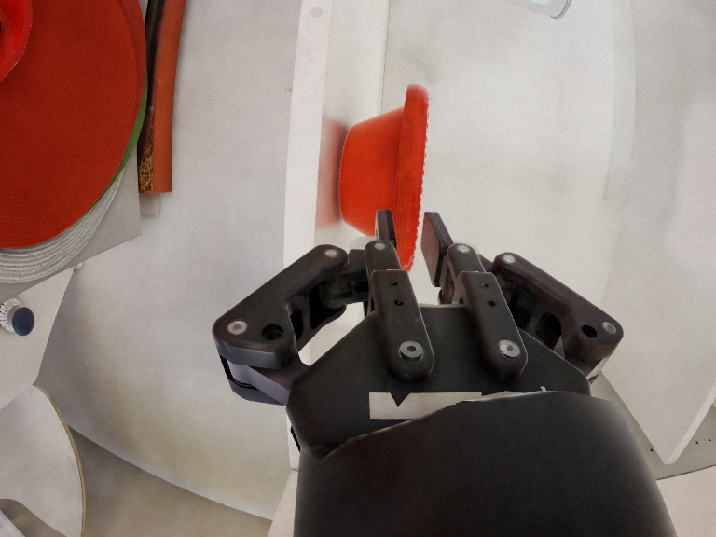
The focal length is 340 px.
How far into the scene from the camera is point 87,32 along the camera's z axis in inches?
10.85

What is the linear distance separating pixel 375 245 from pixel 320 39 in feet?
0.42

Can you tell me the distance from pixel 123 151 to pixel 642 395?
807mm

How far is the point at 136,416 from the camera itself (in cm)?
75.2

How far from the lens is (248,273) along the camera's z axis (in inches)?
21.71

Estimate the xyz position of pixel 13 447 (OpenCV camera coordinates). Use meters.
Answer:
(-0.919, 0.476, 0.484)

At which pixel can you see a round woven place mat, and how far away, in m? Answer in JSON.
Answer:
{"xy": [61, 249], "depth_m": 0.340}

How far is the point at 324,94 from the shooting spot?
6.82 inches

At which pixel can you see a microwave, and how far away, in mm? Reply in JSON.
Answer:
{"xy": [117, 225], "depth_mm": 452}

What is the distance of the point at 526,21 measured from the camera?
35.8cm

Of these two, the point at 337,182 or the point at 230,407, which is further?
the point at 230,407

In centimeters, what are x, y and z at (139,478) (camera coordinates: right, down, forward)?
(-71.8, 69.0, 81.3)

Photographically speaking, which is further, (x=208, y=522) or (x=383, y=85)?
(x=208, y=522)

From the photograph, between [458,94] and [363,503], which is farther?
[458,94]

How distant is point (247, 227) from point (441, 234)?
0.44 metres

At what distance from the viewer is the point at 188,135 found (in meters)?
0.50

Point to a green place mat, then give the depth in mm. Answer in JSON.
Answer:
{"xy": [127, 153], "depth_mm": 433}

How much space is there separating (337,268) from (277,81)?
1.471 feet

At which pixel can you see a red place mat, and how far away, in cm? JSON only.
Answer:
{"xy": [133, 11], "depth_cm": 34.1}

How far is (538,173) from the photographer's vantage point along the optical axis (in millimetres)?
424

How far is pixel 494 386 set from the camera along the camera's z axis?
0.07m
